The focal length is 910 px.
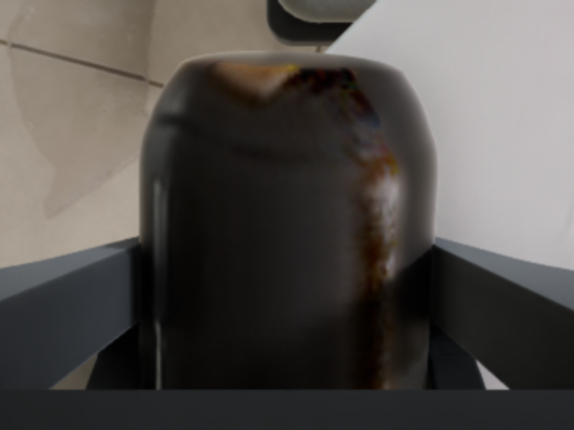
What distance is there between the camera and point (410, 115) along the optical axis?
0.108 metres

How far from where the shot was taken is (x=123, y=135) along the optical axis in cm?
94.3

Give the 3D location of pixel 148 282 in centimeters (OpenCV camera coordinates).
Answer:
(-1.7, 0.8, 11.3)

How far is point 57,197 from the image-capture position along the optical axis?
945 mm

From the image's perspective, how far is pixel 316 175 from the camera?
0.331ft

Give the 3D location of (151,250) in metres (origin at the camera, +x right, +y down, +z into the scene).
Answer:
(-0.017, 0.004, 0.112)

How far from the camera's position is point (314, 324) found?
4.08 inches

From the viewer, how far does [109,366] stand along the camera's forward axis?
11.7cm

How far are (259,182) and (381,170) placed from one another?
14 millimetres

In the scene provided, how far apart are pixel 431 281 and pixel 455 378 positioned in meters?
0.013

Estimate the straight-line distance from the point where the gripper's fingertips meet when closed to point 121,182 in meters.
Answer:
0.830

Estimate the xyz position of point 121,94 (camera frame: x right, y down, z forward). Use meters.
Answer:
(-0.170, -0.124, 0.942)

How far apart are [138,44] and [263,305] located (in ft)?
2.859

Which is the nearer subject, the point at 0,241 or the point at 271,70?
the point at 271,70

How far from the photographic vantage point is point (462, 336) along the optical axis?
0.098 metres

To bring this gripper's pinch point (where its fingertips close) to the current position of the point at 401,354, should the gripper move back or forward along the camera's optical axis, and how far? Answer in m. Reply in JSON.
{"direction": "back", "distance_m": 0.022}

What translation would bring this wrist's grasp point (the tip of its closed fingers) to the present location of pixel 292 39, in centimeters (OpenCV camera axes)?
(0.5, -17.1, 70.8)

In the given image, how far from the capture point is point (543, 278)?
0.269ft

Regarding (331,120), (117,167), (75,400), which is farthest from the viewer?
(117,167)

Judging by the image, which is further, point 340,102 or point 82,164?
point 82,164

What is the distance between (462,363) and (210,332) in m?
0.034

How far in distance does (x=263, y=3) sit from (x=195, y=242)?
0.861 meters

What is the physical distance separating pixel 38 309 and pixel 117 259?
0.026 meters

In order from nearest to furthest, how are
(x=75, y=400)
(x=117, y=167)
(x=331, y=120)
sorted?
(x=75, y=400), (x=331, y=120), (x=117, y=167)

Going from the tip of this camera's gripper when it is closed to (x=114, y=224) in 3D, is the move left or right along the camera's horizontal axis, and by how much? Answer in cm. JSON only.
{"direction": "left", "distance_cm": 17.8}

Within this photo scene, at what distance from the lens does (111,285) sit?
10.1cm
